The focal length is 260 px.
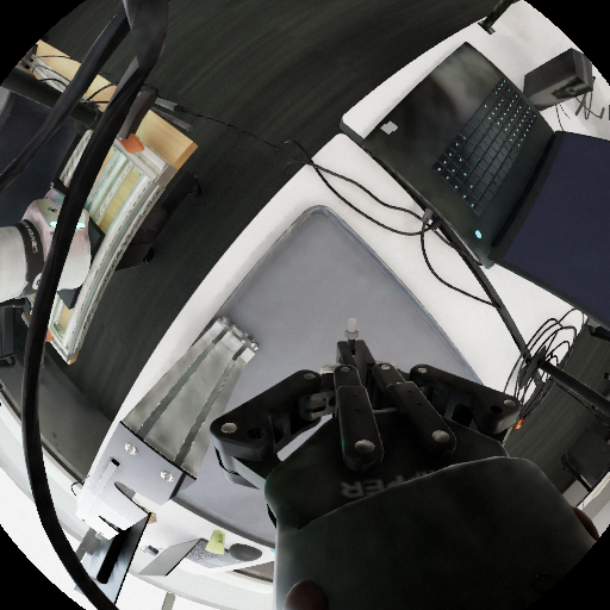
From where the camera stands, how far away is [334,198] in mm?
372

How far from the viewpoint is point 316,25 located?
2.525 ft

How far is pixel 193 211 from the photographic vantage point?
102.1 centimetres

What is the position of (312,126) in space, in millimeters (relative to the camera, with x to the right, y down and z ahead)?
(33, -768, 934)

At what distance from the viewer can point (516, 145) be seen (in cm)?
29.6

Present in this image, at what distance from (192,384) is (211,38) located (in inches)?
63.86

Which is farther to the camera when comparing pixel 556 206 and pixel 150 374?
pixel 150 374

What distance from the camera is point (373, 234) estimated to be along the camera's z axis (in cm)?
38.6

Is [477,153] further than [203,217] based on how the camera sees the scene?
No

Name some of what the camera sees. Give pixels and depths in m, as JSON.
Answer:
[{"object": "black computer mouse", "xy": [238, 549], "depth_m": 0.589}, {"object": "aluminium rack", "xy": [179, 447], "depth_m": 0.184}, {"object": "black laptop", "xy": [516, 163], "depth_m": 0.306}]

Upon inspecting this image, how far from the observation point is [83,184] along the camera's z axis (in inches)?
1.41

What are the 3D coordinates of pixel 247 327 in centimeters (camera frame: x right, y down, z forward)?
(-9.5, 3.6, 41.8)

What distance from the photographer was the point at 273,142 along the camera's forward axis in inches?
37.47

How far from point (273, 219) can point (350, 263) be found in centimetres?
13.7

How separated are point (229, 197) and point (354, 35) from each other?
3.625 feet

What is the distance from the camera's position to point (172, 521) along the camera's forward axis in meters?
0.599

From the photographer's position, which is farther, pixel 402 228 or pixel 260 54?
pixel 260 54

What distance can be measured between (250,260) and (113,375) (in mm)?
1443
